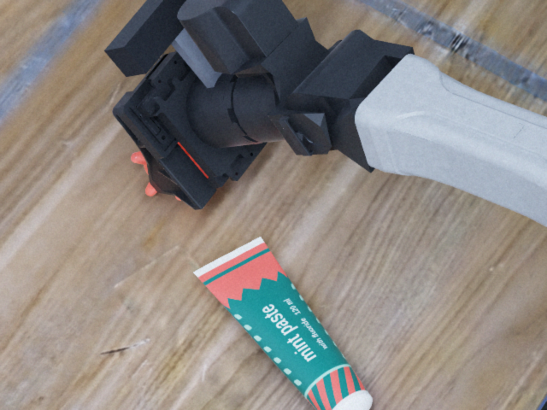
Where along the depth axis is pixel (151, 198), counting from the camera (m)? A rough figure will do. Reply in plain English.
Roughly 1.7 m.
In three-dimensional space, how far apart are pixel (151, 198) and pixel (155, 313) (m)? A rough figure will do. Reply in plain English.
My estimate is 0.1 m.
Now find how far pixel (174, 20) is from pixel (36, 377). I need it in m. A rough figure will do. Reply in plain English.
I get 0.3 m.
How much distance separates the camera from pixel (174, 20) (m)? A rough figure will do. Reply in plain English.
I'd estimate 1.5 m.
Depth of pixel (155, 313) from the viewer (m)? A rough figure will do. Reply in plain English.
Roughly 1.6 m.
Distance between pixel (54, 72) and pixel (486, 258) please
I need it in m. A rough figure will do. Reply in plain English.
roughly 0.4 m
